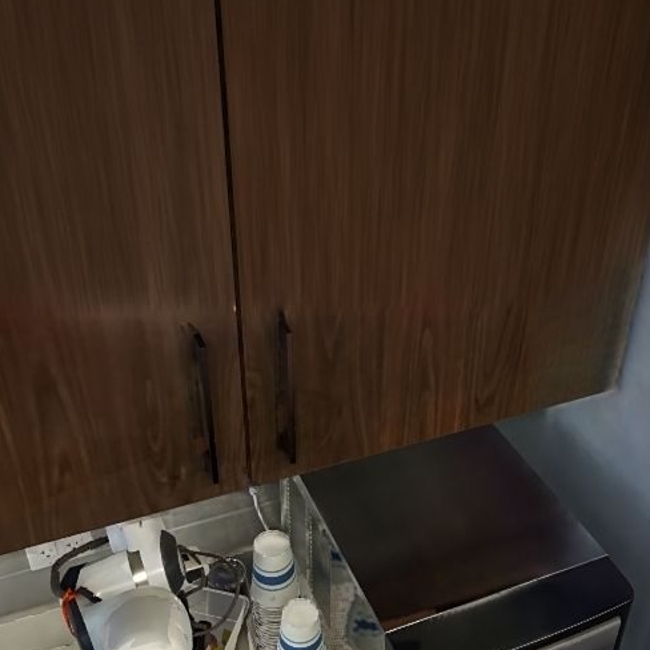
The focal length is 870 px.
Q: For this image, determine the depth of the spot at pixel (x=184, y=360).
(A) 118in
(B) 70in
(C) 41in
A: C
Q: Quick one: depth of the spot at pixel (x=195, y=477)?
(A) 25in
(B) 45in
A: B
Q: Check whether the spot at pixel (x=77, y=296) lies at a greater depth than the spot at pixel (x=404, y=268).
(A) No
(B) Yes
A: A
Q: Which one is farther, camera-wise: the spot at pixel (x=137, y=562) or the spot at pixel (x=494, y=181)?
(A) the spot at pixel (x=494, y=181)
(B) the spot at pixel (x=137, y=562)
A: B
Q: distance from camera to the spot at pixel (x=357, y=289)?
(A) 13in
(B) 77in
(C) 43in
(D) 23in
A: C
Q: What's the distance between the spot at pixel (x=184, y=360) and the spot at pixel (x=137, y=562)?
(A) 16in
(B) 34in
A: A
